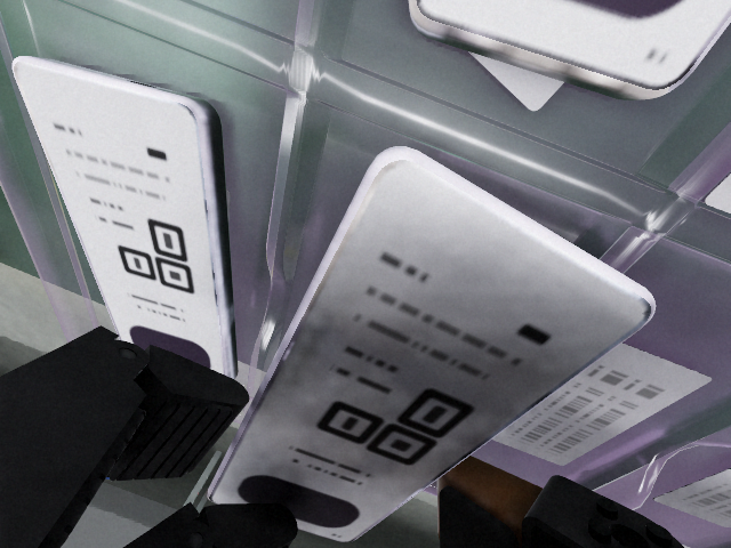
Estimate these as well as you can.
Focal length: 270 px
How far does the camera sit from the light grey triangle at (535, 95)? 2.7 in
Is it the case that the spot at (96, 89) lies farther from the camera than the spot at (599, 384)? (yes/no) no
what depth is the spot at (120, 314) at 5.2 in
Taking 2.8 in as the threshold, is the spot at (160, 258) beyond it from the camera? (yes/no) yes
Check which of the spot at (110, 254) and the spot at (276, 425) is farther from the camera. the spot at (110, 254)
camera to the spot at (359, 327) distance pls 2.3 in
